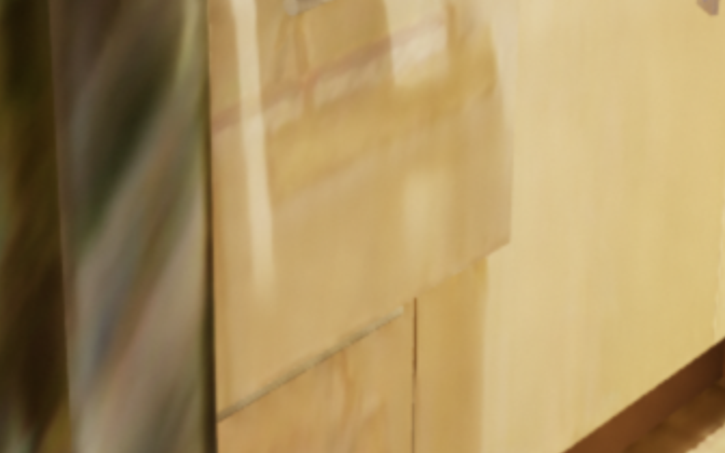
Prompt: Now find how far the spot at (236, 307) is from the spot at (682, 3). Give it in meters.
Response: 0.60 meters or so.

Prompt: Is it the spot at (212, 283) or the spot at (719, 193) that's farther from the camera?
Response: Farther: the spot at (719, 193)

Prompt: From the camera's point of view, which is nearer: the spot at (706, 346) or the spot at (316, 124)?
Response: The nearer one is the spot at (316, 124).

